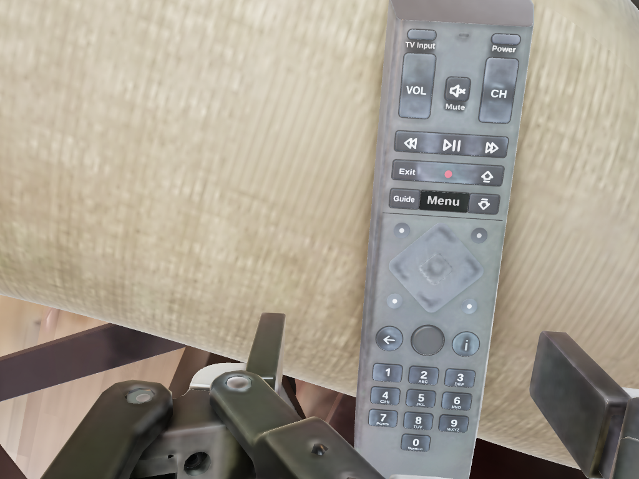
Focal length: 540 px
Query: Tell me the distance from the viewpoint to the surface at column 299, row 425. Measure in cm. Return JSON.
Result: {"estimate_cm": 9.3}
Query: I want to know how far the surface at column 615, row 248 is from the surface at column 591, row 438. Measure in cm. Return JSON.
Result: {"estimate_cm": 10.1}
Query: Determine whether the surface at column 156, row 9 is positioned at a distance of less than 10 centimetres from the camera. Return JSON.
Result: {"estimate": false}
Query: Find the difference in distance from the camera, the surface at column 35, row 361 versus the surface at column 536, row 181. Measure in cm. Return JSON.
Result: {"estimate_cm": 79.9}
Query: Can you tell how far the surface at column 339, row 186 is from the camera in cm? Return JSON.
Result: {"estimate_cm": 19.6}
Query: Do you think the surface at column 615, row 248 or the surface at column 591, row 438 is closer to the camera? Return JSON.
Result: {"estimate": "surface at column 591, row 438"}
